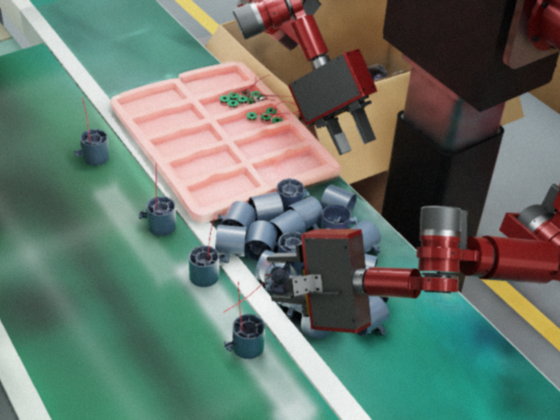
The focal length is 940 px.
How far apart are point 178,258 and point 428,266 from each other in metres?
0.573

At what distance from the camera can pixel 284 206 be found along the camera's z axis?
71.04 inches

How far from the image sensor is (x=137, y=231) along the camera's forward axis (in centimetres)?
177.5

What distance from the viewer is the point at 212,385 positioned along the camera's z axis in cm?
152.5

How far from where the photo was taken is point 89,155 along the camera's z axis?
1.888 metres

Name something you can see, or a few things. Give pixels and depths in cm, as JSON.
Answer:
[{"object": "fan housing", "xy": [200, 278], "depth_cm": 166.3}, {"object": "grey housing", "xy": [283, 285], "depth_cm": 151.2}, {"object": "white rail", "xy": [346, 412], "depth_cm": 149.0}, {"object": "pink tray", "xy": [206, 156], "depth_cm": 192.0}]

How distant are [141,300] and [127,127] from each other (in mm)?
461

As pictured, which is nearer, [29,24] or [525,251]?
[525,251]

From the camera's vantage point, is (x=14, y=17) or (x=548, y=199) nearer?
(x=548, y=199)

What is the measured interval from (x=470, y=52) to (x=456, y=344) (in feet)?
1.669

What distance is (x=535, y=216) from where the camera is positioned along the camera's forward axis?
1.512m

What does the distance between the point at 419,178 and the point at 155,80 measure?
2.108 ft

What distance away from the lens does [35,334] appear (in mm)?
1585

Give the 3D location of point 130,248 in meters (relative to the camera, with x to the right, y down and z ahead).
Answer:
(-0.275, 0.072, 1.741)

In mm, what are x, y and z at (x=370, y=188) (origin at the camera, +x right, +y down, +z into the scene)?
(225, -53, 2348)

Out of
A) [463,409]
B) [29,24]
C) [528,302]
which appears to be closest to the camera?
[463,409]

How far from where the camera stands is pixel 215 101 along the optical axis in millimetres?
2061

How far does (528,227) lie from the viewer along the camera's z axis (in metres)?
1.506
